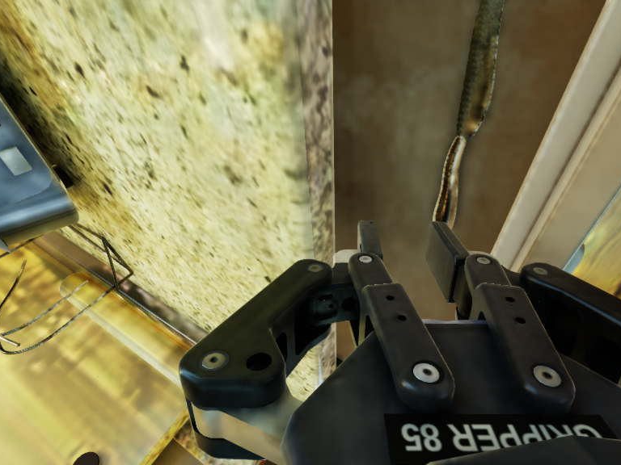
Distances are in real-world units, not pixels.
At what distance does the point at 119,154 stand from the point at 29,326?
1.326ft

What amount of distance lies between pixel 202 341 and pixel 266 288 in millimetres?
25

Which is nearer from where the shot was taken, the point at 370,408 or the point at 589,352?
the point at 370,408

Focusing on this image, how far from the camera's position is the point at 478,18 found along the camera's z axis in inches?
8.77

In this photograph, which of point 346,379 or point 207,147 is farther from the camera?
point 207,147

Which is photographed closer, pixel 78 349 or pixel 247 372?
pixel 247 372

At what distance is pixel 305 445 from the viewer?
67 millimetres

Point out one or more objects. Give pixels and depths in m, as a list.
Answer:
- dinner knife (487, 18): 0.219 m
- wire rack (120, 261): 0.450 m

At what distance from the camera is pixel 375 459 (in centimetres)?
6.3

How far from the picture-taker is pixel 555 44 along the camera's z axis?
207 mm

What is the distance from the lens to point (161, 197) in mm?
268

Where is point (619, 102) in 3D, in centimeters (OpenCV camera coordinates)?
(9.9, -4.2, 10.6)

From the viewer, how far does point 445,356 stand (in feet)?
0.277

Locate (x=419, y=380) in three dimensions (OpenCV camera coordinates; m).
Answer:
(0.022, 0.030, 0.070)

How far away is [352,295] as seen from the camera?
122 millimetres

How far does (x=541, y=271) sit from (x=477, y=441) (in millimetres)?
74

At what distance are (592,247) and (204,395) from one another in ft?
4.157

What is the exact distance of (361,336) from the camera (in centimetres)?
11.0
